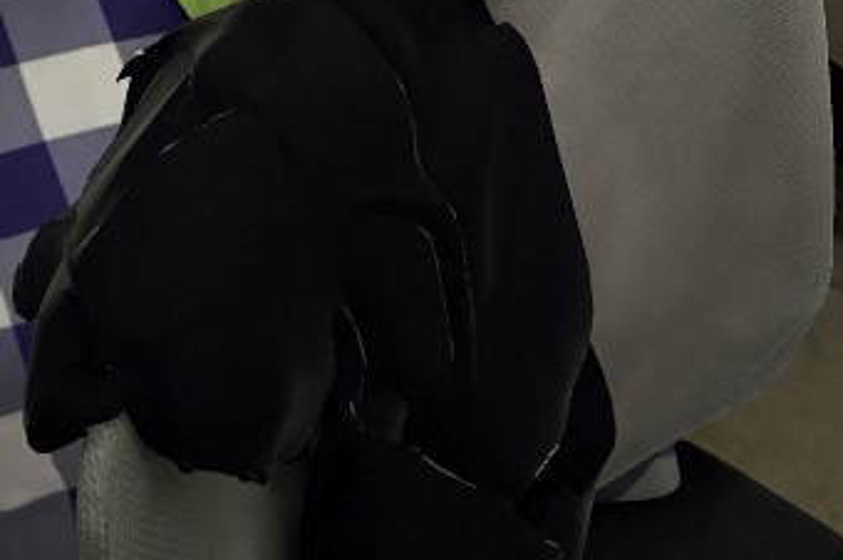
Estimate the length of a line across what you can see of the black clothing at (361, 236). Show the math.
True size ≈ 21.2 cm
Edge pixels: (32, 236), (582, 236)
Size in pixels = 582 − 32 = 550 px
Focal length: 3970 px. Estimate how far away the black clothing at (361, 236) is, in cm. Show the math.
Distance = focal length × true size ÷ size in pixels = 3970 × 21.2 ÷ 550 = 153.0 cm
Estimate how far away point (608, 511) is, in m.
2.001
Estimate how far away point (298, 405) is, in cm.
140.9
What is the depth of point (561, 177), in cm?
152.0
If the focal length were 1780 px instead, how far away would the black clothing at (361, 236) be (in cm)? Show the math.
Distance = focal length × true size ÷ size in pixels = 1780 × 21.2 ÷ 550 = 68.6 cm
